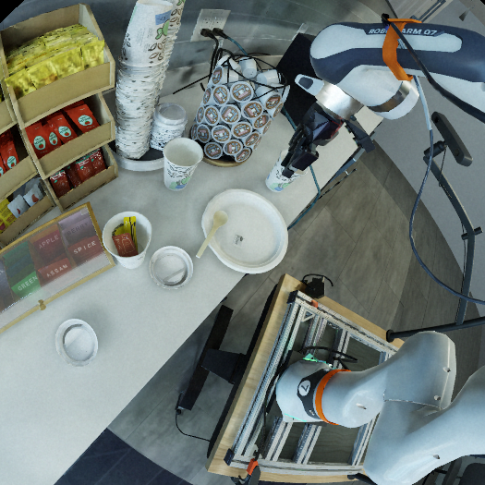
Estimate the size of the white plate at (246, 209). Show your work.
True span ≈ 22.2 cm
Edges: (213, 198), (278, 263)
Span in the image = √((278 - 213)² + (263 - 198)²) = 92 px
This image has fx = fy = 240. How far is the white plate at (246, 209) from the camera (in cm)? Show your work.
Depth = focal length · true span / span in the image = 240 · 22.2 / 92 = 57.9 cm
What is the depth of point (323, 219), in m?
1.980
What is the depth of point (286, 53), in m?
0.622
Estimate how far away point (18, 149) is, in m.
0.275
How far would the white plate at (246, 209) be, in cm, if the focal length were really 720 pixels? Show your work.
Depth = focal length · true span / span in the image = 720 · 22.2 / 92 = 173.7 cm
